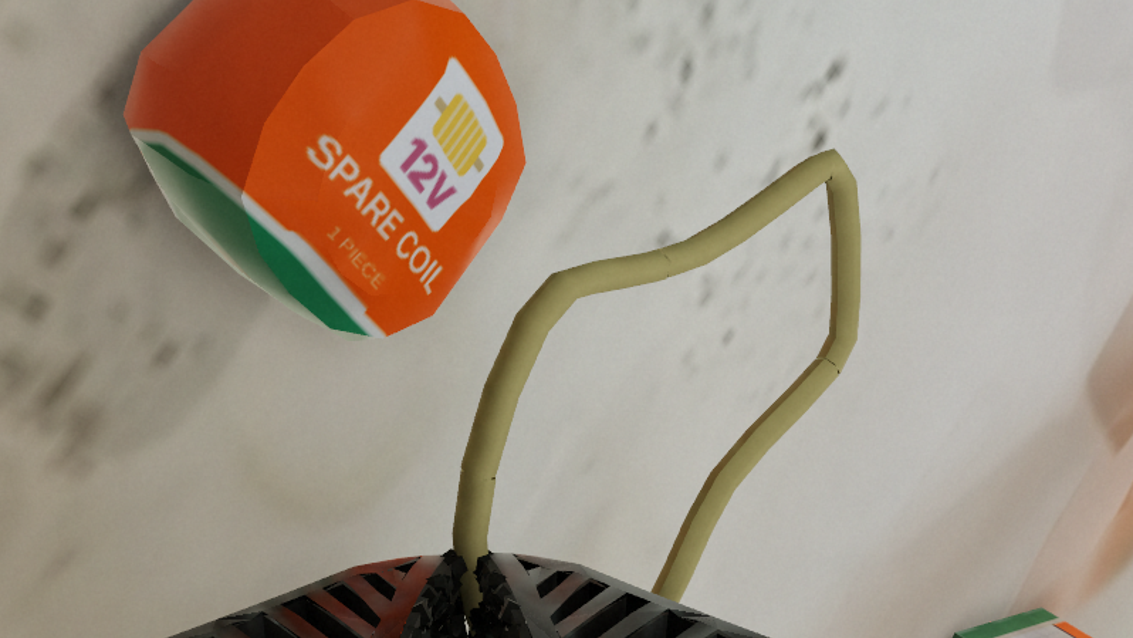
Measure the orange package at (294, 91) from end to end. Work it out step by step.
Physical span ≈ 3.5 cm
Opposite edges: (193, 0), (476, 255)
Span in the image = √((476 - 193)² + (255 - 0)²) = 381 px
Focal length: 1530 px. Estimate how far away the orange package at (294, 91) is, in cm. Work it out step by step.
Depth = focal length × physical span / span in the image = 1530 × 3.5 / 381 = 14.1 cm
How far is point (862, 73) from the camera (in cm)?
23.1
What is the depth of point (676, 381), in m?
0.232
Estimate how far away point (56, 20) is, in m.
0.138
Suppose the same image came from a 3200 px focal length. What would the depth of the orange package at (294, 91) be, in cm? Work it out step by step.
Depth = focal length × physical span / span in the image = 3200 × 3.5 / 381 = 29.4 cm
